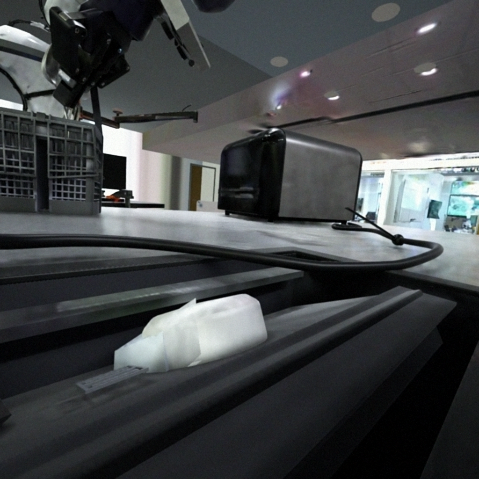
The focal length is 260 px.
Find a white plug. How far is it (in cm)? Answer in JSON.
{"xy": [228, 316], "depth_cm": 7.5}
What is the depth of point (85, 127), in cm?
32.7
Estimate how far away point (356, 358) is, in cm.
6.4
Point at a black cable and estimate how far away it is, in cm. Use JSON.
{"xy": [264, 258], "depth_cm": 12.4}
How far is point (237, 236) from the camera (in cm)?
25.1
